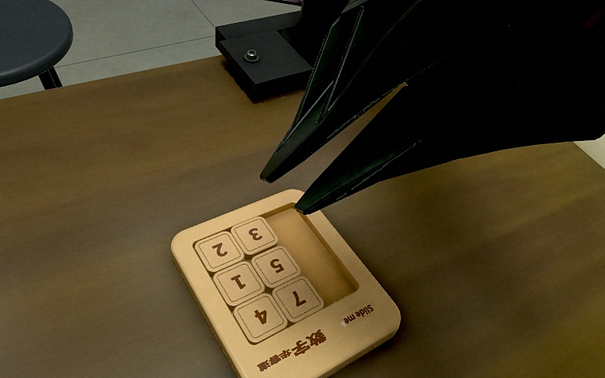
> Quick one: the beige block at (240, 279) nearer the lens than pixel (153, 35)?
Yes
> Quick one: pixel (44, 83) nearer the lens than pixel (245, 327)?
No
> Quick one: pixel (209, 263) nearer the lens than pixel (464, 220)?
Yes
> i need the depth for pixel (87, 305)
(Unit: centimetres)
About 31.9 centimeters from the camera.
